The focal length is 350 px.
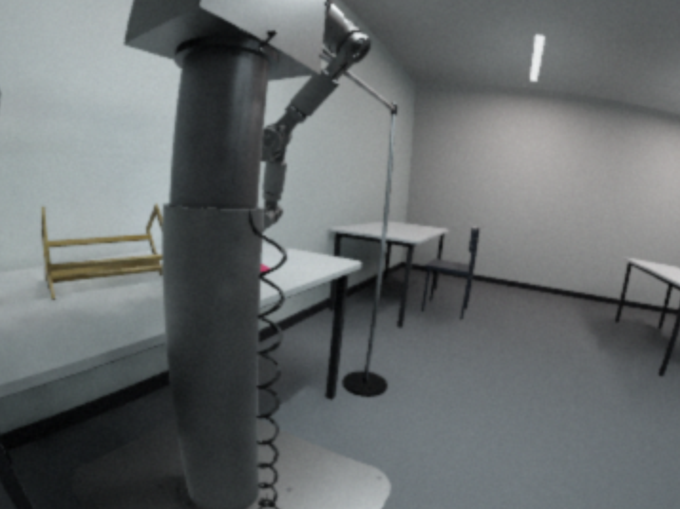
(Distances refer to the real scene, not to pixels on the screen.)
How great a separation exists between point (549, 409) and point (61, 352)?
219.6 centimetres

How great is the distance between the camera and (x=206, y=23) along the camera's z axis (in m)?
0.338

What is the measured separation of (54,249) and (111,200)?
0.325 m

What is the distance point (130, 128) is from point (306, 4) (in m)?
1.138

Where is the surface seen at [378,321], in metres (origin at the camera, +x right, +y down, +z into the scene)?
(0.335, 0.575, 2.920)

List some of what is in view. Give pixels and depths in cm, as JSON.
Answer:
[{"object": "wooden rack", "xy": [71, 274], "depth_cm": 79.8}]

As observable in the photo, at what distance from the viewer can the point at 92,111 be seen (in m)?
1.041

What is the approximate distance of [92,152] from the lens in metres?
1.088

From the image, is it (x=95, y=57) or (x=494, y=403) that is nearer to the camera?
(x=95, y=57)

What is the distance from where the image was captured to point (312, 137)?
2.529 metres

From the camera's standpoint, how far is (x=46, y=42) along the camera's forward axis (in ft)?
2.529

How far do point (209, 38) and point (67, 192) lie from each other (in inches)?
42.78

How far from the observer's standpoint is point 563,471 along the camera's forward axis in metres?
1.116

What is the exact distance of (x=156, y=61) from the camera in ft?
4.091

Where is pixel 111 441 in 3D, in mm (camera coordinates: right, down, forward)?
(-943, 798, 1084)

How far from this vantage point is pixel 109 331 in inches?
24.28

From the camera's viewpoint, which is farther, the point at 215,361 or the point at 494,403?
the point at 494,403

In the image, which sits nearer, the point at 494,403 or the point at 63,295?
the point at 63,295
